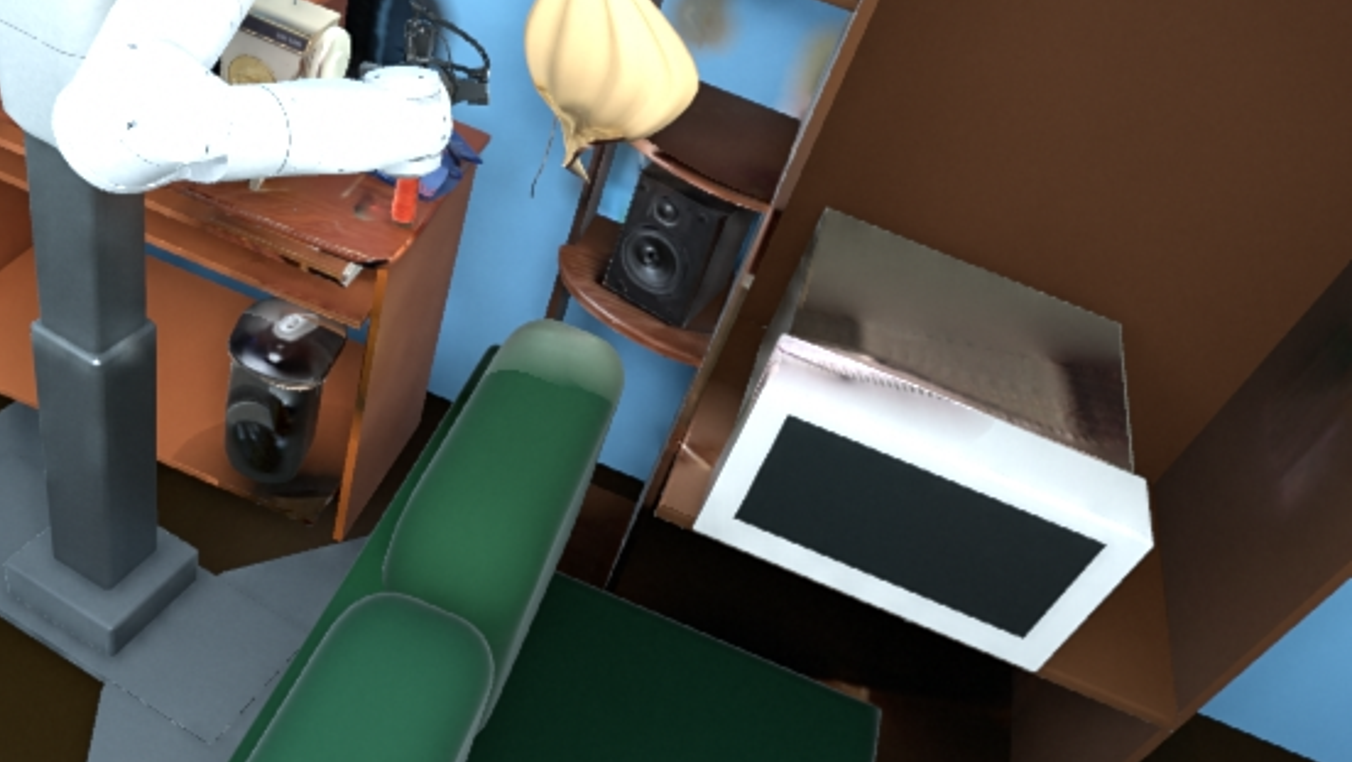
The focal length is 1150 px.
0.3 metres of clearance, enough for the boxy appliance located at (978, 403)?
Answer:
no
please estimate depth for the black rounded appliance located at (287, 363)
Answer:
around 1.84 metres
